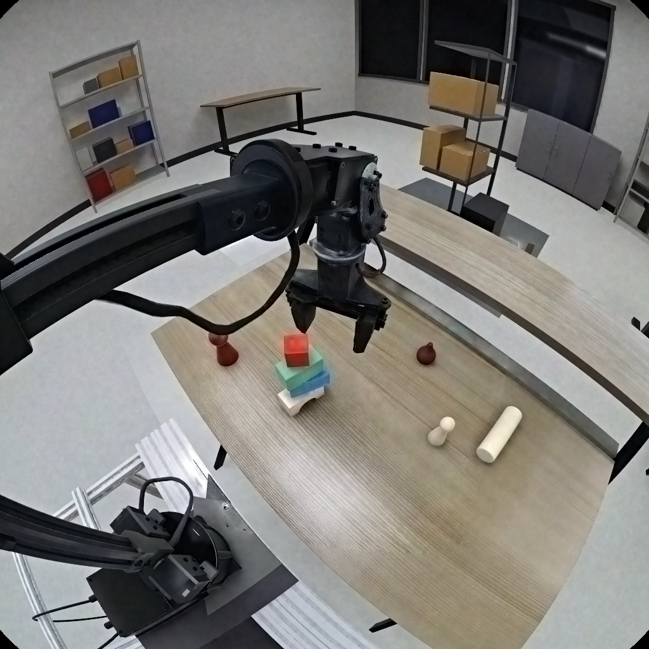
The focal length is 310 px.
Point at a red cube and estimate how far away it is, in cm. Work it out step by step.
Position in the image: (296, 353)
Edge pixels: (295, 334), (297, 366)
Apparent size = √((297 - 295)² + (366 - 334)²) = 32 px
Actual size ≈ 4.0 cm
Depth = focal length × actual size / apparent size = 310 × 4.0 / 32 = 38.8 cm
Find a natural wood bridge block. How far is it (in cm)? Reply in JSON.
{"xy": [286, 403], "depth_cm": 41.0}
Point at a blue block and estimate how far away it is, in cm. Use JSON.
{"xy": [300, 389], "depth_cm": 40.6}
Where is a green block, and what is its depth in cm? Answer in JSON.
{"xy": [315, 367], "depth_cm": 39.0}
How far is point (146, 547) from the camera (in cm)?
16.7
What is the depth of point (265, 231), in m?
0.146
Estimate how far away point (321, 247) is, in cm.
23.0
